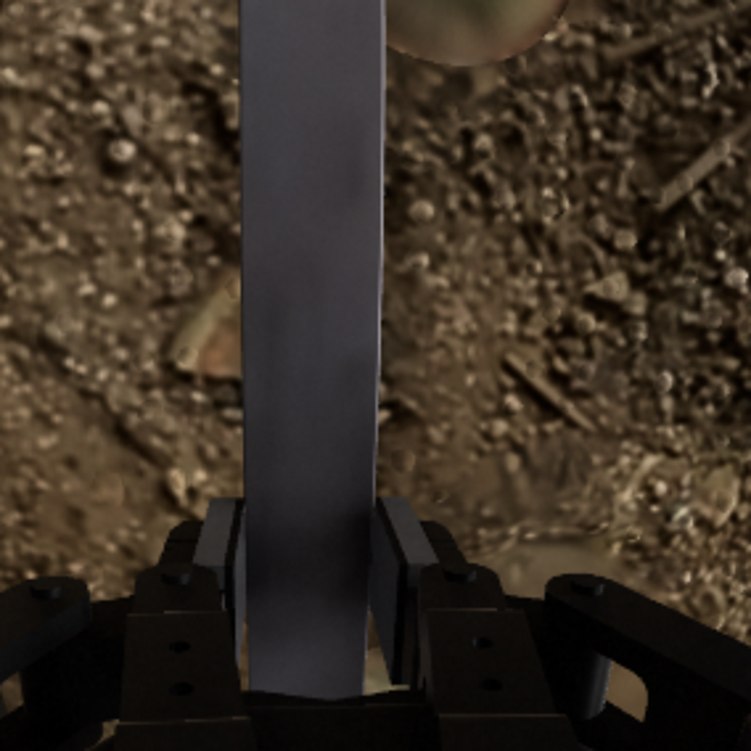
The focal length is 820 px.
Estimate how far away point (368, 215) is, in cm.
13.6
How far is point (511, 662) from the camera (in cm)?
8.3
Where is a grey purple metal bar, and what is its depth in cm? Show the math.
Position in the image: (323, 548)
Opposite edges: (240, 338), (380, 338)
Size in the image = 380 - 240 = 140 px
Actual size: about 2.5 cm
Depth = focal length * actual size / size in the image = 820 * 2.5 / 140 = 14.6 cm
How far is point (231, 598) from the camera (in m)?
0.126
